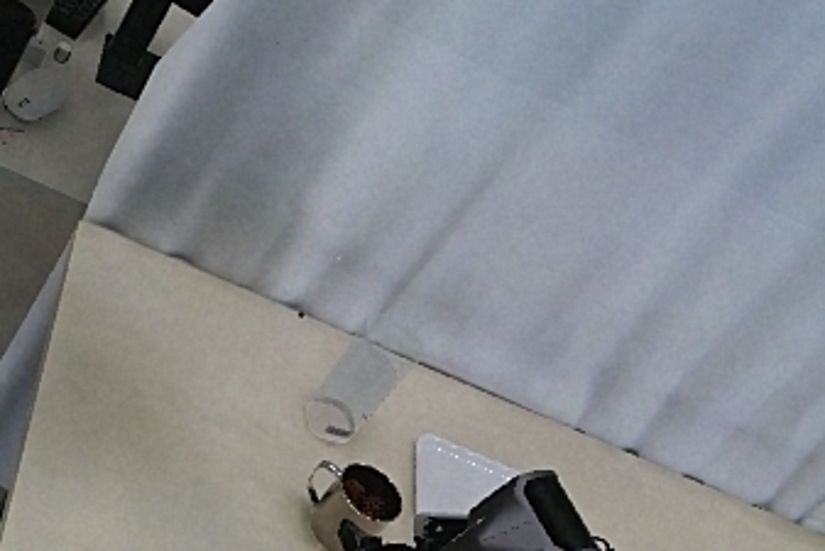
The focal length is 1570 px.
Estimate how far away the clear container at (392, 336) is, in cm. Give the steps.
Real span ≈ 18.4 cm
Edges: (312, 430), (410, 321)
Apparent span = √((410 - 312)² + (430 - 321)²) = 147 px
Distance = focal length · real span / apparent span = 1570 · 18.4 / 147 = 196.5 cm
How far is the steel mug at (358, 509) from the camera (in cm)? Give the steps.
Real span ≈ 10.2 cm
Edges: (313, 509), (401, 509)
Apparent span = 401 - 313 = 88 px
Distance = focal length · real span / apparent span = 1570 · 10.2 / 88 = 182.0 cm
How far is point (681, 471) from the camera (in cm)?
227.3
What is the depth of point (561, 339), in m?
2.12
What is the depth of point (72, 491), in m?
1.69
